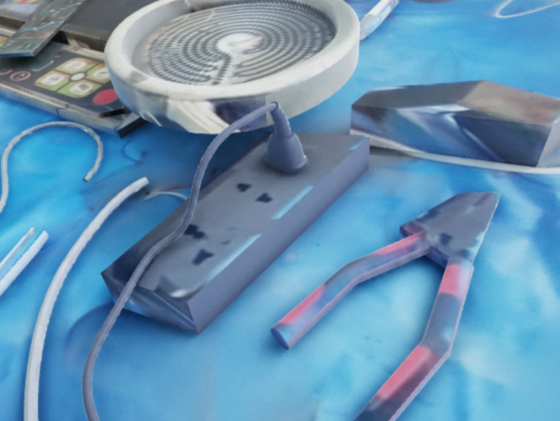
Is it the point at [288, 202] or the long circuit board @ [52, 17] that's farther from the camera?

The long circuit board @ [52, 17]

Which is farther out, the point at [462, 132] or the dark power strip @ [227, 221]?

The point at [462, 132]

What's the distance from my viewpoint to the grey angular block @ [448, 131]?

310 millimetres

How far are the grey angular block @ [448, 131] and the light grey cord @ [28, 405] from each other?

282 millimetres

distance camera the dark grey cord @ [196, 184]

236 millimetres

Estimate, in the real 3D scene, the distance from the dark power strip @ [227, 221] to the dark grey cord @ [196, 184].

32 millimetres

